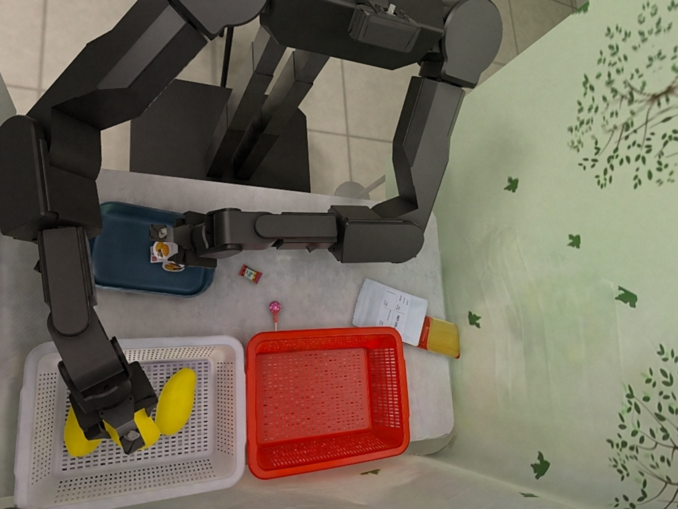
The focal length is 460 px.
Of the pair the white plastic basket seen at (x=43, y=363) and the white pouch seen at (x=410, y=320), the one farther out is the white pouch.
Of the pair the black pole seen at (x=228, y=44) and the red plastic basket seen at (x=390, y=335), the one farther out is the black pole.
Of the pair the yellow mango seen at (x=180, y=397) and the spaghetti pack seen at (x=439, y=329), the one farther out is the spaghetti pack.
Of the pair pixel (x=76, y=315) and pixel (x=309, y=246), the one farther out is pixel (x=309, y=246).
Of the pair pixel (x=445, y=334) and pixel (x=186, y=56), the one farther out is pixel (x=445, y=334).
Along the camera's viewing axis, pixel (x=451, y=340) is 117.3 cm out.
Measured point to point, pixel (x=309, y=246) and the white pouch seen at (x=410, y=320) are 40.9 cm apart.
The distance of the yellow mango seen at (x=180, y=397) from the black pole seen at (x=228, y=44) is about 127.1 cm.
